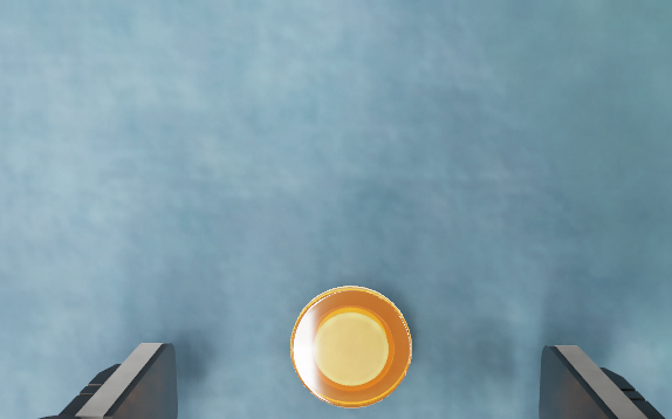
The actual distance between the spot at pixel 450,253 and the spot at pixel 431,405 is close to thirty-nine millimetres.
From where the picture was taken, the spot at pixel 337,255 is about one hundred fifty millimetres away.
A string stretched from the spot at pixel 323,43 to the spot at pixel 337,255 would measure fifty-two millimetres.
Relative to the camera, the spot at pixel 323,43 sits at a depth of one hundred forty-six millimetres.
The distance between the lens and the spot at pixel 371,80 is one hundred forty-six millimetres.
